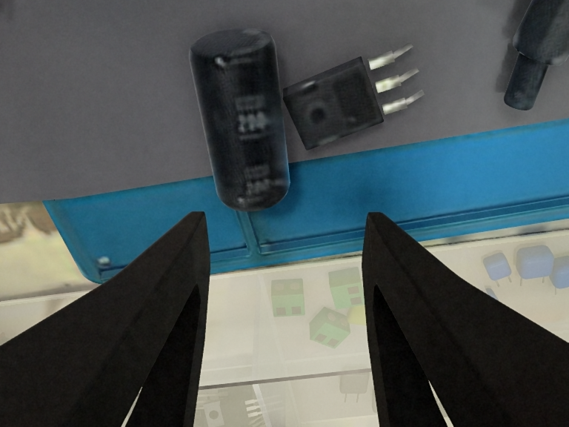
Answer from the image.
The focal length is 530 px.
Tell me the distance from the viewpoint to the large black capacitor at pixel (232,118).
0.116 m.
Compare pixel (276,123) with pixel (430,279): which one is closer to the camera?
Pixel (430,279).
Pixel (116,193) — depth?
0.156 m.
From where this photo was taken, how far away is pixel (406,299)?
0.075 m.
